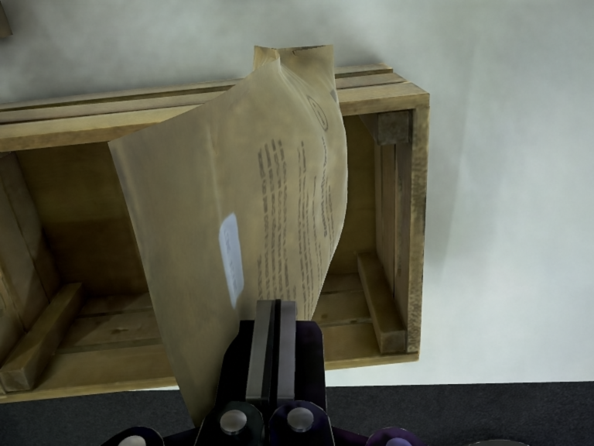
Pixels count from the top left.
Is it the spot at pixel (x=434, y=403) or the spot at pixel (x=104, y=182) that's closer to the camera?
The spot at pixel (x=104, y=182)

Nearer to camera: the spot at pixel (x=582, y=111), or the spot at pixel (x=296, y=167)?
The spot at pixel (x=296, y=167)

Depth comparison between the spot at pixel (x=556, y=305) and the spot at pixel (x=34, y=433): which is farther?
The spot at pixel (x=34, y=433)

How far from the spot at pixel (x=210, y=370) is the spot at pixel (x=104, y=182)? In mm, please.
383 mm

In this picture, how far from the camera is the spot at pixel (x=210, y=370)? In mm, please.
108 mm

